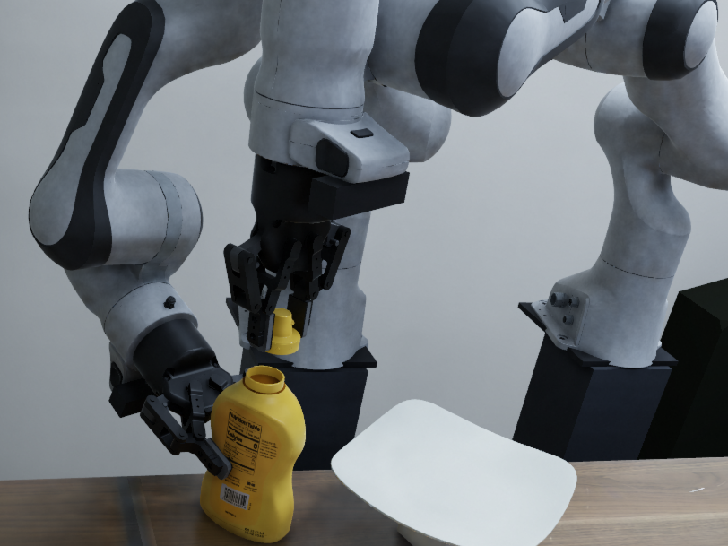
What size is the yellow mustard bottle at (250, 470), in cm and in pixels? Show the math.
True span ≈ 17.1 cm
Edges: (240, 535), (268, 366)
Span in pixels = √((268 - 240)² + (535 - 366)²) = 171 px
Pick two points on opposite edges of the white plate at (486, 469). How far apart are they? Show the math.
True span ≈ 21.2 cm
Edges: (355, 438), (556, 524)
Span in pixels = √((556 - 355)² + (524 - 438)²) = 219 px
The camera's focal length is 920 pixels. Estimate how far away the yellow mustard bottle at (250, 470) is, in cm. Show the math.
Distance from the camera = focal length × true span / span in pixels = 920 × 17.1 / 171 = 92.0 cm
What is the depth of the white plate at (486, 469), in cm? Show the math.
Distance from the camera = focal length × true span / span in pixels = 920 × 21.2 / 219 = 89.1 cm
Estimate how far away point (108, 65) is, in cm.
82.1
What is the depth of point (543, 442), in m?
1.486
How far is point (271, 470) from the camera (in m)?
0.856
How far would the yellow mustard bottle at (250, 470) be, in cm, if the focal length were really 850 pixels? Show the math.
Distance from the camera = focal length × true span / span in pixels = 850 × 17.1 / 171 = 85.0 cm
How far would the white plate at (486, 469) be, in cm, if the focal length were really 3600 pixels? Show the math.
Distance from the camera = focal length × true span / span in pixels = 3600 × 21.2 / 219 = 348.5 cm
